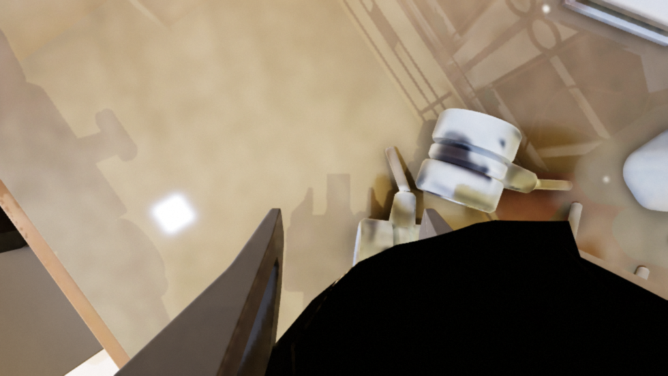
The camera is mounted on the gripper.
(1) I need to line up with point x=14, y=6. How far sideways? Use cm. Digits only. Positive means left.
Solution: +17.7
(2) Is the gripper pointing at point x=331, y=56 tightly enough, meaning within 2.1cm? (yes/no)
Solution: Yes.
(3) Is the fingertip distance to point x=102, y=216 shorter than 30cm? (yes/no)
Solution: Yes.
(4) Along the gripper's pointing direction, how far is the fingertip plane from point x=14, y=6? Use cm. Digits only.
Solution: 14.2
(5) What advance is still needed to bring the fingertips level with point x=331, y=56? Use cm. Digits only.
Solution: 12.5
